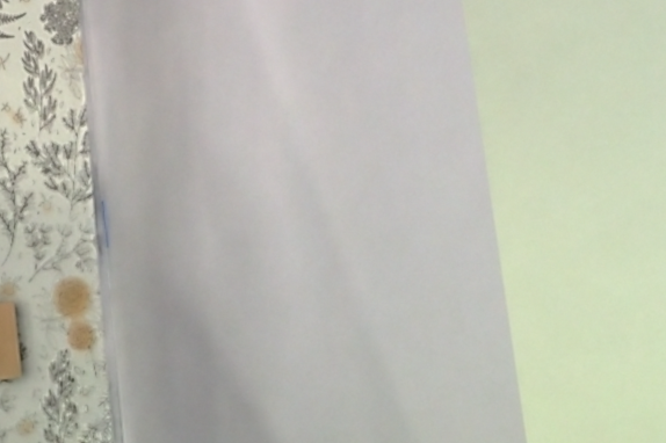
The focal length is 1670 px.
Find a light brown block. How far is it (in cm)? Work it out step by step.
Location: (0, 311)
Opposite edges: (0, 302), (8, 379)
Apparent size = sqrt((8 - 0)**2 + (379 - 302)**2) = 77 px
Real size ~ 7.6 cm
Distance from the camera = focal length * real size / apparent size = 1670 * 7.6 / 77 = 164.8 cm
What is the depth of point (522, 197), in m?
2.66
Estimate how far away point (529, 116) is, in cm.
268.9
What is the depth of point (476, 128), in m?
0.84
